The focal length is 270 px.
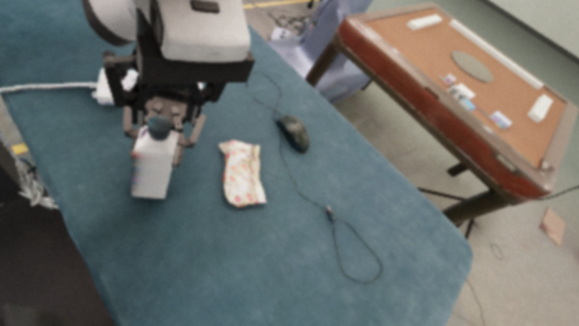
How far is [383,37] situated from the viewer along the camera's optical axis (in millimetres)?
1220

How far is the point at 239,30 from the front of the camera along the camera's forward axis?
185 millimetres

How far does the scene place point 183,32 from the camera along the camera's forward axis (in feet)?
0.521

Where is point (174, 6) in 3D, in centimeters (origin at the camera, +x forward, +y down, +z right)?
(15.9, -10.6, -8.2)

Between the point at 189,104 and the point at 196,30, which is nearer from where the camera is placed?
the point at 196,30

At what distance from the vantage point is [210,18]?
17.2 cm

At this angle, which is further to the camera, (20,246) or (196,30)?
(20,246)

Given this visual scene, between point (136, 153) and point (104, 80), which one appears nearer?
point (136, 153)

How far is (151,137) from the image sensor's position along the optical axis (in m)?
0.349

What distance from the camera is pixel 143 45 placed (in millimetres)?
168

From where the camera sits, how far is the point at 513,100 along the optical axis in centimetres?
138.0

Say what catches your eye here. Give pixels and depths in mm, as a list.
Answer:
- computer mouse (287, 126): 682 mm
- long white bar (502, 60): 1605 mm

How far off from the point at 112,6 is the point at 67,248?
82.7 centimetres

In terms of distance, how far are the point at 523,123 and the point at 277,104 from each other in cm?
110.5

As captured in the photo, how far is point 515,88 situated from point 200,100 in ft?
5.443

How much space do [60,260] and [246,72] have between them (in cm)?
98.7

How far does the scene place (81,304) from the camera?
2.485 ft

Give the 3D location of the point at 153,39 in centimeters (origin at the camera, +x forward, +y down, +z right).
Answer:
(17.5, -9.2, -10.6)
